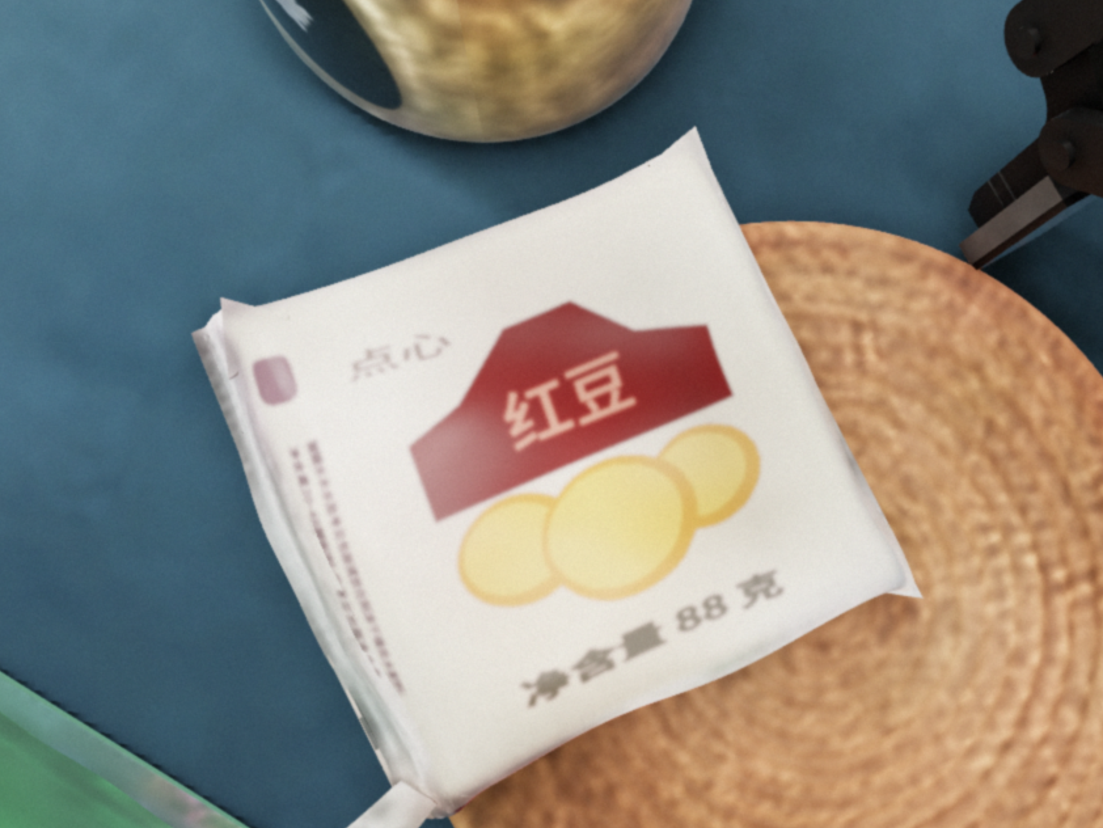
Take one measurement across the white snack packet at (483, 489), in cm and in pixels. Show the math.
Physical size ≈ 9.1 cm
Edges: (290, 583), (796, 339)
Apparent size = √((796 − 290)² + (583 − 339)²) = 562 px
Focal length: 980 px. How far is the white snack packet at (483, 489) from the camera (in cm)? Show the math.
Depth = focal length × physical size ÷ apparent size = 980 × 9.1 ÷ 562 = 15.9 cm
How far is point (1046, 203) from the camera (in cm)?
17.5
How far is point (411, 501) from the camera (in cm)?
14.7
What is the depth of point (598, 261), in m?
0.16
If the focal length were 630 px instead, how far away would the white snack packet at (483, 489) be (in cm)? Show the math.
Depth = focal length × physical size ÷ apparent size = 630 × 9.1 ÷ 562 = 10.2 cm
